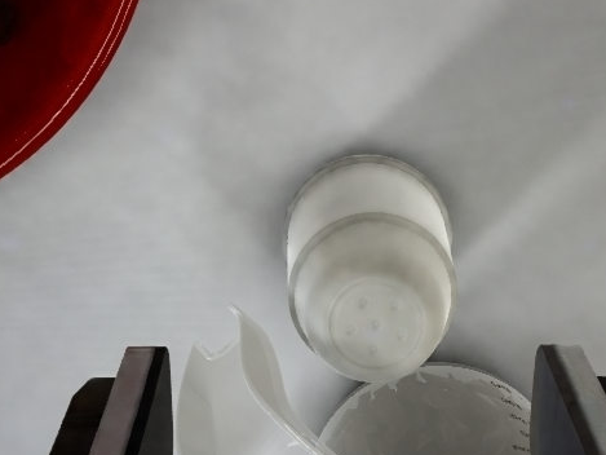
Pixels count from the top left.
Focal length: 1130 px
What depth would a depth sensor at the camera report for the small white shaker at column 352, row 263? (Unit: mm) Leave out the unit.
Answer: 233
I need to know: is the spot at pixel column 163, row 279 over 200 mm from the camera? (yes/no)
Answer: yes
What's the camera's distance to the spot at pixel column 185, row 325? (Unit: mm) Leave out the unit.
Answer: 311
Find which of the spot at pixel column 98, row 433 and the spot at pixel column 278, row 85 lies farther from the camera.
Answer: spot at pixel column 278, row 85
Could you estimate how far the spot at pixel column 560, row 32 is from the camera? (Unit: mm) Leave out the unit.
Answer: 291
How far is the spot at pixel column 209, row 275 from me, looking through this camera? (Unit: mm) Leave out the unit.
Answer: 308
What's the z-distance of the spot at pixel column 189, row 83 from the camera? (Unit: mm) Leave out the unit.
Answer: 295
